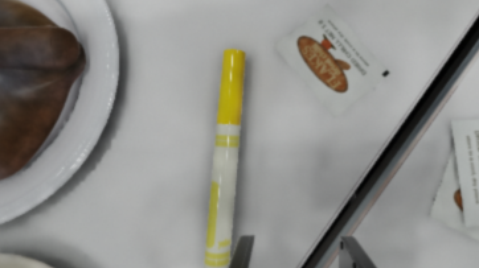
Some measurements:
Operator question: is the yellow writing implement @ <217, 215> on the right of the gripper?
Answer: no
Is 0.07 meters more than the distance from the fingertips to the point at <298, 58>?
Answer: no
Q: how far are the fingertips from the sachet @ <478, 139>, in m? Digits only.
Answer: 0.139
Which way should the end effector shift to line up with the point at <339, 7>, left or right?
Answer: right
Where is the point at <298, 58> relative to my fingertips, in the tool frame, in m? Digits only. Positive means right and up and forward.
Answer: (0.006, 0.098, 0.063)
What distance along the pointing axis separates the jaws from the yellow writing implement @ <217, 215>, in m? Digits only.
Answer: 0.050
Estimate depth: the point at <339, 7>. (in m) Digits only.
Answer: 0.193
